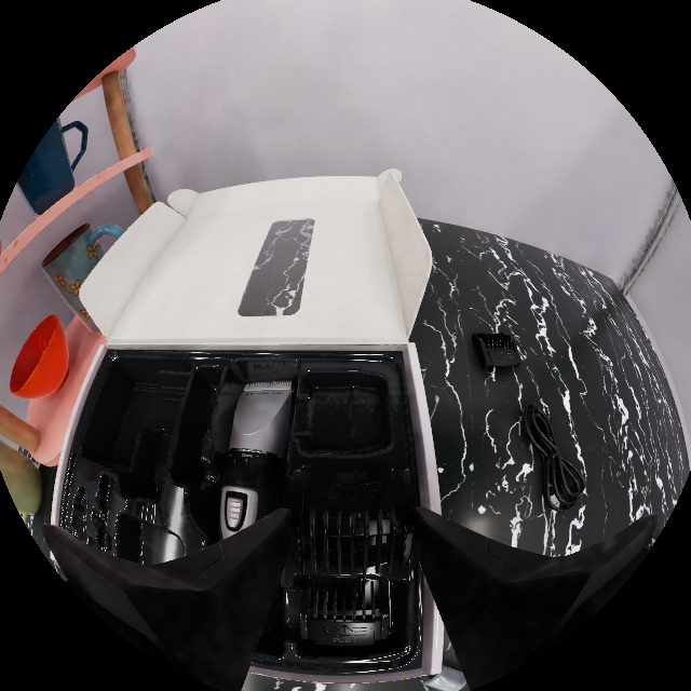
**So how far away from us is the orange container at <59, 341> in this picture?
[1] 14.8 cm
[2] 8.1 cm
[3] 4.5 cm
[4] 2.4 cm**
1

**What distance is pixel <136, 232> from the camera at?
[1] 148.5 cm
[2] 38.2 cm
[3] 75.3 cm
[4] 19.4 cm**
4

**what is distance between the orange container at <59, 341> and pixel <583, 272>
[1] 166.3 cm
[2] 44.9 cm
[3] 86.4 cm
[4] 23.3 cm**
3

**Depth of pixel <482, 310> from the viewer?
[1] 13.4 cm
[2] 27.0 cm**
2

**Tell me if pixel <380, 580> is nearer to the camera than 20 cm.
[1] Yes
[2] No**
1

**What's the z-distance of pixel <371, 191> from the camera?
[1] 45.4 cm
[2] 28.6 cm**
2

